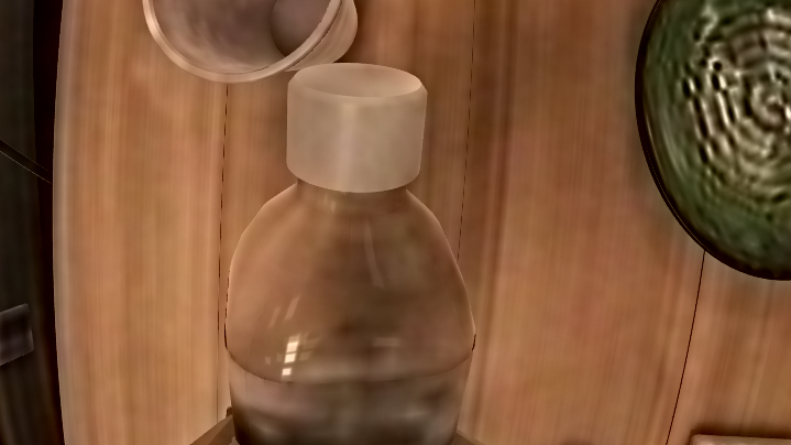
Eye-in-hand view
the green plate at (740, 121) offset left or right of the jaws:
right 10 in
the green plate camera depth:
13 in
